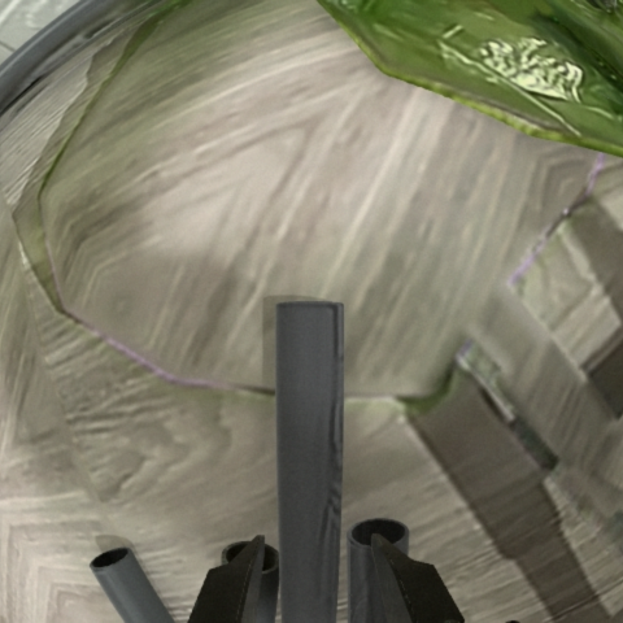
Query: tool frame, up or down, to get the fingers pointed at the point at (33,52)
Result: Up
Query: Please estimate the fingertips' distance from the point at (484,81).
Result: 8.8 in
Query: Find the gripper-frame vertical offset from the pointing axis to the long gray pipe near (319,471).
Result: Up 1.0 in
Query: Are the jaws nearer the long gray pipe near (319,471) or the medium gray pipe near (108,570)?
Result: The long gray pipe
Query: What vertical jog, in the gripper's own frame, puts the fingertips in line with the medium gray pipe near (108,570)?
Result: Down 2.0 in
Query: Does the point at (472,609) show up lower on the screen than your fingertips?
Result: Yes
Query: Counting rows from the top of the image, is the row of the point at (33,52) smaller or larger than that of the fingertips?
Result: Smaller
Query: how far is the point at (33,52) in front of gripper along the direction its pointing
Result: 1.1 in
